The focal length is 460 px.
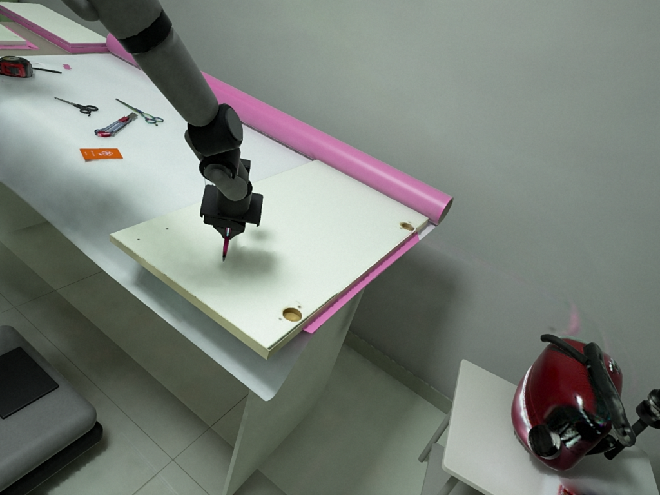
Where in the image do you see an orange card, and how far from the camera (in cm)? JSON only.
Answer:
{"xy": [104, 151], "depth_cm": 112.0}

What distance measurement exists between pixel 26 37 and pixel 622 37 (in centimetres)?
188.3

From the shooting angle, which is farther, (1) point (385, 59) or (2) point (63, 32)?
(2) point (63, 32)

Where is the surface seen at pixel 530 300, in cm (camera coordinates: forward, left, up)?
(151.8, -66.1, -17.4)

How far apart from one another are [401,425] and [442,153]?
3.374 ft

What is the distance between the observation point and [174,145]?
124.7cm

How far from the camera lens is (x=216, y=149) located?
0.651 m

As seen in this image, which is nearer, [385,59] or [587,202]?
[587,202]

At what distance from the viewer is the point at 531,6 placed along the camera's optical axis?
4.050ft

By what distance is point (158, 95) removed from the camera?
1507 mm

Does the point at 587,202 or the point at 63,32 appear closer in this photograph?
the point at 587,202

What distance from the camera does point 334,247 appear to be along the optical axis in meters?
1.008

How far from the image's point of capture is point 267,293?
2.717 feet

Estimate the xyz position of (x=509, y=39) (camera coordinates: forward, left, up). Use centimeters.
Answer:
(129.0, -50.4, 58.4)

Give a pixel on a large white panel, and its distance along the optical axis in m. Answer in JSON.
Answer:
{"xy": [331, 258], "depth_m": 0.972}

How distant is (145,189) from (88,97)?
0.529m

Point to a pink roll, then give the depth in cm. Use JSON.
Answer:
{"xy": [381, 175], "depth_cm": 128.8}

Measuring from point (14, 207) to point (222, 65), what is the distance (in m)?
1.109

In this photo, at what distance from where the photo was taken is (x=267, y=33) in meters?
1.715

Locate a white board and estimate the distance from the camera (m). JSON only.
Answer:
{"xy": [65, 25], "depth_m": 1.736}

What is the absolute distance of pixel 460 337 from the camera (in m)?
1.714
